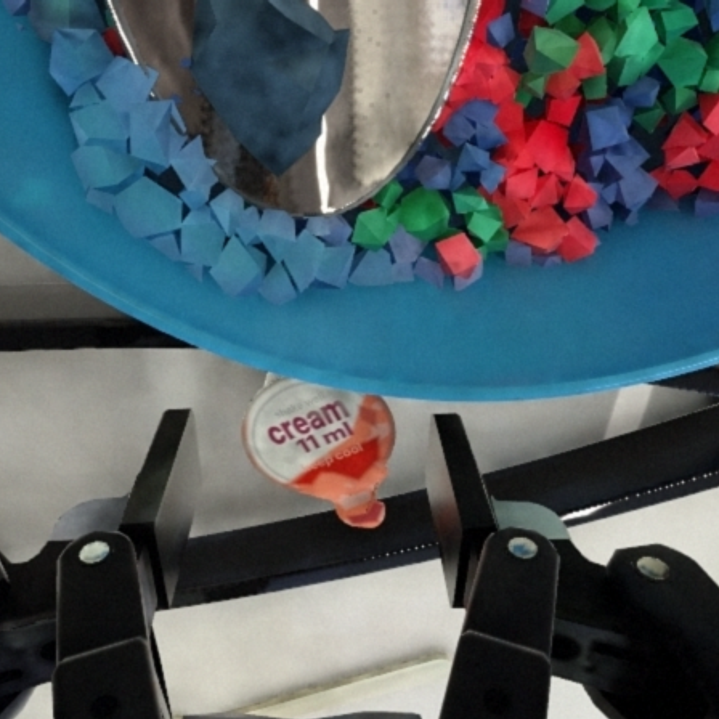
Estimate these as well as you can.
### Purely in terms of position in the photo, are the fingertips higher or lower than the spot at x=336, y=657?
higher

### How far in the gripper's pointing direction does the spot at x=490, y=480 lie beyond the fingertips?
1.7 centimetres

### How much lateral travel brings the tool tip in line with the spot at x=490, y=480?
right: 4.8 centimetres

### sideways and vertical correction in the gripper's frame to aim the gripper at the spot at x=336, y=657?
right: 0.6 centimetres, down: 11.8 centimetres

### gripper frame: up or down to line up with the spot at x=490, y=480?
down

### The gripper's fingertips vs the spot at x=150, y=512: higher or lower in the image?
higher

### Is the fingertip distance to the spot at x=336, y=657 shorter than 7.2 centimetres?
no

